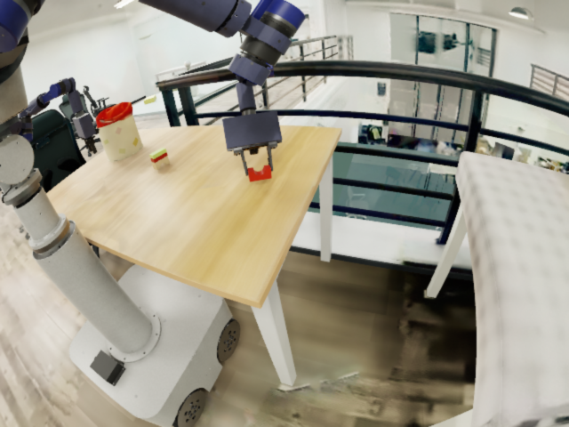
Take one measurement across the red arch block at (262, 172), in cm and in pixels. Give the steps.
True span ≈ 6.1 cm
Opposite edges: (248, 175), (271, 171)
Span in pixels = √((271 − 248)² + (175 − 171)²) = 23 px
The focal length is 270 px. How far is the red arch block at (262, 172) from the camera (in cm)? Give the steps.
Distance = focal length × true span / span in pixels = 270 × 6.1 / 23 = 71.6 cm
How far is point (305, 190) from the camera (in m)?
0.691
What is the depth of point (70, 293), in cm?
55.0
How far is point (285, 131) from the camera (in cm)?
104.6
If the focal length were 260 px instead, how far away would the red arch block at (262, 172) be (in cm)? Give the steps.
Distance = focal length × true span / span in pixels = 260 × 6.1 / 23 = 69.0 cm
